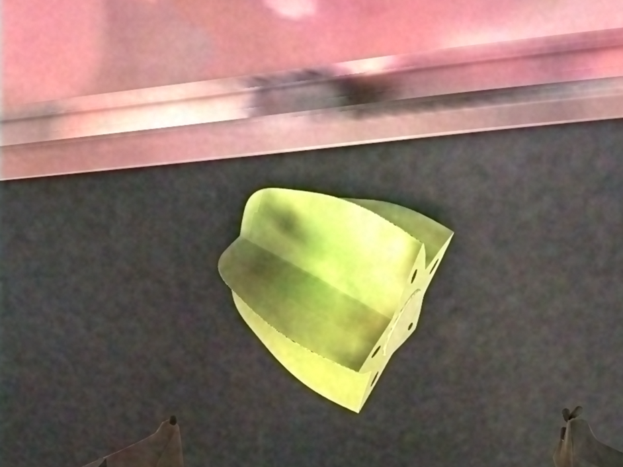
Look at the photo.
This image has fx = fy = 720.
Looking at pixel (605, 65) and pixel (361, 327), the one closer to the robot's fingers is pixel (361, 327).
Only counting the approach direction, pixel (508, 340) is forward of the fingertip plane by 3 inches.
